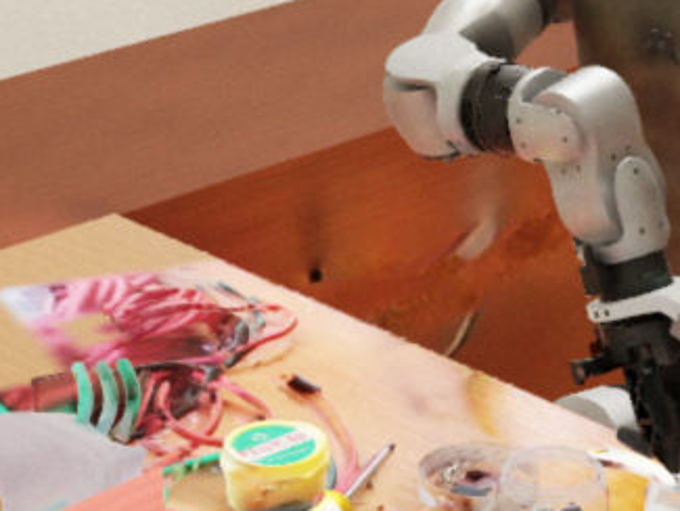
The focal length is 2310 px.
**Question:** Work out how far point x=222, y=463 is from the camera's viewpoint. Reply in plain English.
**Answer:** Roughly 5.1 feet.

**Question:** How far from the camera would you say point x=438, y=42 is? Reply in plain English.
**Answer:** 5.1 feet, roughly.

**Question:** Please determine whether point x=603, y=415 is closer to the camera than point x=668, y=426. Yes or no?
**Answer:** No

